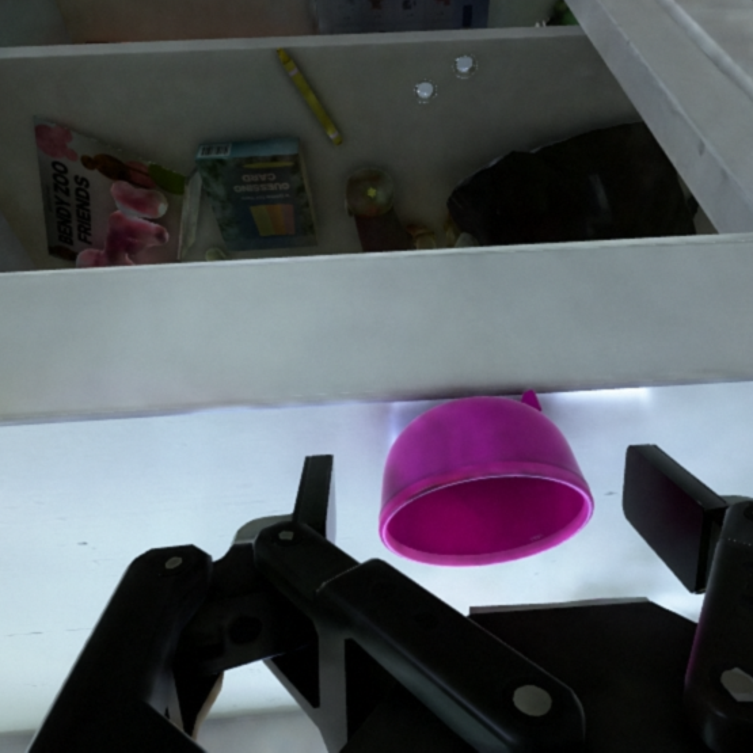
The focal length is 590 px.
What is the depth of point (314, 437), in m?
0.18
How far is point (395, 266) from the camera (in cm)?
20.8
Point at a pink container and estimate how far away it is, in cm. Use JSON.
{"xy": [474, 509], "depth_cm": 19.2}
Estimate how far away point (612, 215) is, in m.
0.50
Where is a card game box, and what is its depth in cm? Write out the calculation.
Pixel: (239, 178)
Endpoints: (253, 139), (260, 249)
Apparent size = √((260 - 253)² + (249 - 139)²) = 110 px
True size ≈ 10.3 cm
Distance from the camera = focal length × true size / apparent size = 590 × 10.3 / 110 = 55.2 cm
